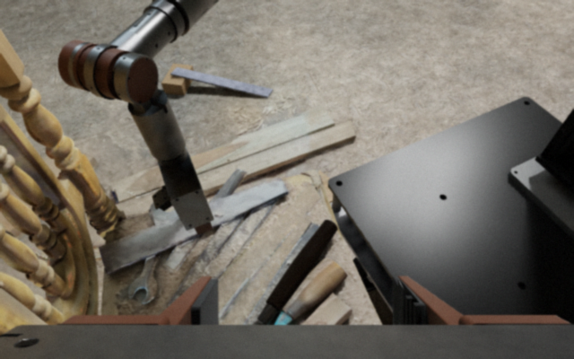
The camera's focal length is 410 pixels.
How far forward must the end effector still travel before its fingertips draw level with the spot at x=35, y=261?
268 mm
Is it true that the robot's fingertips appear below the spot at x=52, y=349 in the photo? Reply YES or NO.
NO
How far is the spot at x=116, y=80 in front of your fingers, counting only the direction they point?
273 mm
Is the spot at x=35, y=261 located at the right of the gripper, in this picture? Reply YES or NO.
NO
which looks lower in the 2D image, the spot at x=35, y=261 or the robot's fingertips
the robot's fingertips
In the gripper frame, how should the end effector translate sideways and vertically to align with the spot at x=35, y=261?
left by 279 mm, then down by 42 mm
